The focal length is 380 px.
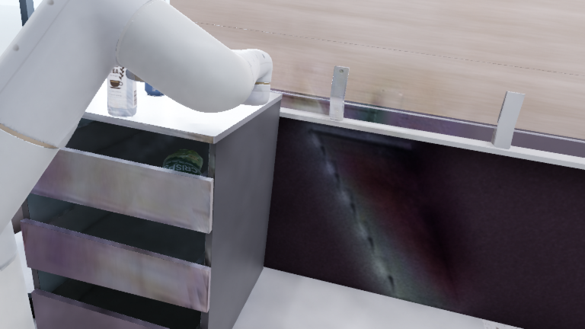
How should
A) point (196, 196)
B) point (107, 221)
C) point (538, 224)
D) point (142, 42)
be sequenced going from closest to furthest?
point (142, 42), point (196, 196), point (107, 221), point (538, 224)

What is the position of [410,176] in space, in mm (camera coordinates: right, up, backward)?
(481, -48, -1554)

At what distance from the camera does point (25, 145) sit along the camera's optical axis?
1.515 feet

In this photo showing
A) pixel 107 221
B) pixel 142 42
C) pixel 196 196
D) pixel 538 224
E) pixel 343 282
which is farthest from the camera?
pixel 343 282

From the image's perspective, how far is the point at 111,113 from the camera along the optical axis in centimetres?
92.2

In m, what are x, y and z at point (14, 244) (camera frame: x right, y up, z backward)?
(-0.500, -0.143, -0.688)

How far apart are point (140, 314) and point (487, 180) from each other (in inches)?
54.52

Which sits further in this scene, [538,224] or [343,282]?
[343,282]

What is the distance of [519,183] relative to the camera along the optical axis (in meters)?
1.473

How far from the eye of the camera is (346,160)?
1590 millimetres

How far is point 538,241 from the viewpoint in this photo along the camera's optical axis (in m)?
1.531

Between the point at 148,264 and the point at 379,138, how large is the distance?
960mm

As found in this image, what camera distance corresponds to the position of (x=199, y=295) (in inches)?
41.75

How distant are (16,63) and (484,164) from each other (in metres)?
1.485

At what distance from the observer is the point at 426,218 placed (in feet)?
5.248

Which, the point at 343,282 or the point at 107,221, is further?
the point at 343,282

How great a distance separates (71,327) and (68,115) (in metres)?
1.041

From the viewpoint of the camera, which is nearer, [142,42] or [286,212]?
[142,42]

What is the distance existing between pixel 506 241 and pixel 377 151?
25.17 inches

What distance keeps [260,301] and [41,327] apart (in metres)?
0.786

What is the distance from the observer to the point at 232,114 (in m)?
1.093

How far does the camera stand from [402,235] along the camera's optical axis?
164.9 centimetres

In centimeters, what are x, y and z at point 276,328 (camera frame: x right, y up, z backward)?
(-6.1, -64.6, -150.6)
